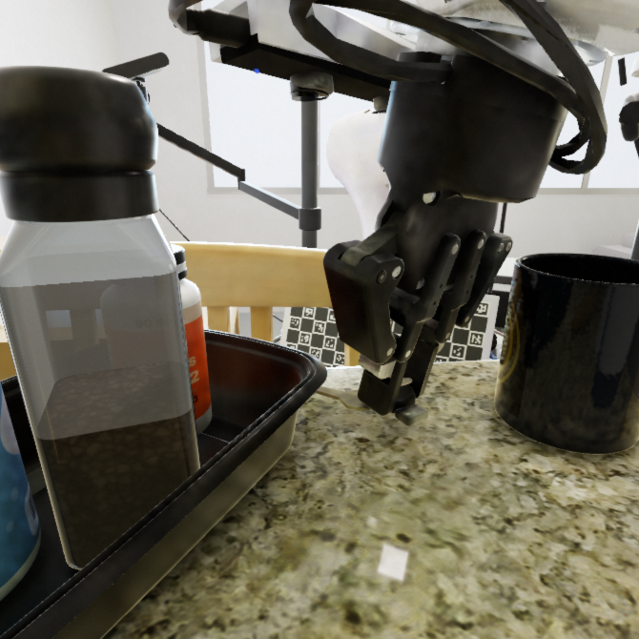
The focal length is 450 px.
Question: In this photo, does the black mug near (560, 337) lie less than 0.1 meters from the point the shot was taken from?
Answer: no

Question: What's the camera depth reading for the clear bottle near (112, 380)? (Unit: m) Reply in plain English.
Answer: The camera sees the clear bottle near (112, 380) at a depth of 0.154 meters.

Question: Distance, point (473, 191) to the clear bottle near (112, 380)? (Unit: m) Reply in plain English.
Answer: In the real scene, point (473, 191) and the clear bottle near (112, 380) are separated by 0.152 meters, point to point.

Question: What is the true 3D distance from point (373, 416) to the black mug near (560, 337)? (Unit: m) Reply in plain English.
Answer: The black mug near (560, 337) lies at a distance from point (373, 416) of about 0.118 meters.

